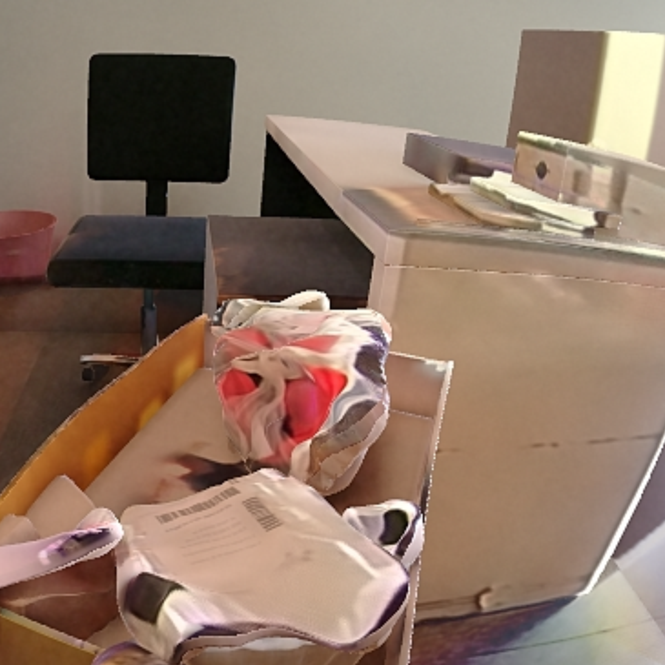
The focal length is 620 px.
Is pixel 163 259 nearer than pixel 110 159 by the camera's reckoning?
Yes

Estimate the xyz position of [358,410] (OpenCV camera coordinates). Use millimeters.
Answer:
(16, 50, 391)

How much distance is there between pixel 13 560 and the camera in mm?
257

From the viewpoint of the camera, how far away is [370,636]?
0.244 m

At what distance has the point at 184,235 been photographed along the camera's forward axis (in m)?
1.493

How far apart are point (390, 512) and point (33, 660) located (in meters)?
0.212

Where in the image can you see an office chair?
[168, 113]

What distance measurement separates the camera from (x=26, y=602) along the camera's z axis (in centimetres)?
25.5

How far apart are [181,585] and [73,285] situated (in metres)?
1.143

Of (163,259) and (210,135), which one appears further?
(210,135)

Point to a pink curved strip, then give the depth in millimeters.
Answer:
(64, 547), 271 millimeters

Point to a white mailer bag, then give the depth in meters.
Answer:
[197, 565], 0.301 meters

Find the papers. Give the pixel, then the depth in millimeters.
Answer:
(505, 195), 814 millimeters

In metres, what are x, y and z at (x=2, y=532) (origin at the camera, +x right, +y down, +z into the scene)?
(-0.182, 0.111, 0.296)

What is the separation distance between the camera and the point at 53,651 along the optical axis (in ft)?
0.822

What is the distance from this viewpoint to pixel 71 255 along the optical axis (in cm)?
127.9

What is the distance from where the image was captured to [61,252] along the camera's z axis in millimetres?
1295

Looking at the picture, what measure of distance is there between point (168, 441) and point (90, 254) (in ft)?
3.128

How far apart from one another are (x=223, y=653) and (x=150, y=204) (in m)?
1.569

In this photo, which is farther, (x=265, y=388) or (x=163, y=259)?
(x=163, y=259)

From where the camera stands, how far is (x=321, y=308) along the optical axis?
0.555m
